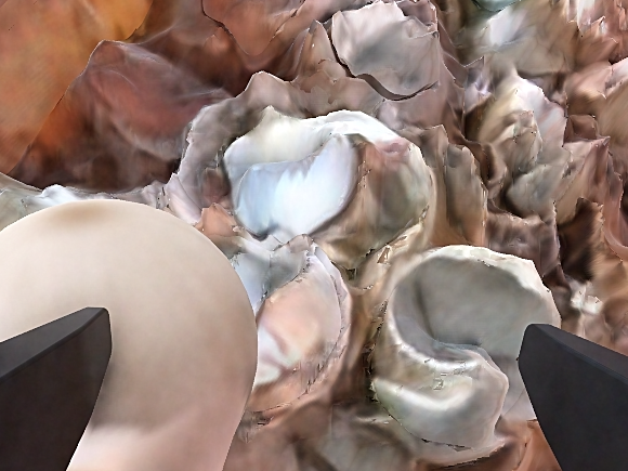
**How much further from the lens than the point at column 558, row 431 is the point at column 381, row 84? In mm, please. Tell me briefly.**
By about 167mm.

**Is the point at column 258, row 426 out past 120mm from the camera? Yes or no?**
yes

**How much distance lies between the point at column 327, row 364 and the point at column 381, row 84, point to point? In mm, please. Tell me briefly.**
Best guess: 138mm.

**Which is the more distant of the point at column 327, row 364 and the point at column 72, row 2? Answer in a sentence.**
It would be the point at column 72, row 2.

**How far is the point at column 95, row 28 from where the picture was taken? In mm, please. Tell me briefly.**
About 272mm.

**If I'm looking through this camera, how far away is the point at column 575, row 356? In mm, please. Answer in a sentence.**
The camera is 95mm from the point at column 575, row 356.

